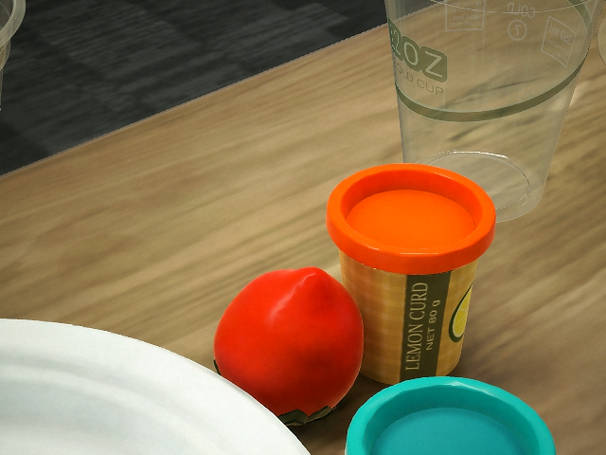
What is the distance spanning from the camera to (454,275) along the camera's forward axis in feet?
1.40

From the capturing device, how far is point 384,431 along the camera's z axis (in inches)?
14.18

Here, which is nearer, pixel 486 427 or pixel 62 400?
pixel 486 427

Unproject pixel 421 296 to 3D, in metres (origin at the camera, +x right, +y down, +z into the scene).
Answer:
(0.035, 0.020, 0.427)

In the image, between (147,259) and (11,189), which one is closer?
(147,259)

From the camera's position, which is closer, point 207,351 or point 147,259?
point 207,351

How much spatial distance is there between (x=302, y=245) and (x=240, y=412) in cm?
11.7

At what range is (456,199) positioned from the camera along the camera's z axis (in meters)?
0.45

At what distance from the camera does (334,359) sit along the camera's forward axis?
1.368ft

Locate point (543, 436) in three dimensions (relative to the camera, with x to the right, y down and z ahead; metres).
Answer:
(0.059, 0.051, 0.350)

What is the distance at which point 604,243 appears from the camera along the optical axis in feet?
1.69

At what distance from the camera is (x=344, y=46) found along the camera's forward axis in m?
0.64

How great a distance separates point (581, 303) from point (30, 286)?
188mm

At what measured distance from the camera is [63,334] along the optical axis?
0.43 m

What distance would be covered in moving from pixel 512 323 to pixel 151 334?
119 millimetres

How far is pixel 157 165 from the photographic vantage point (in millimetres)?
555

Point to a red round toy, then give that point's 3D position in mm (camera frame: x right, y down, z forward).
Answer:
(301, 341), at (0, 33, 411)
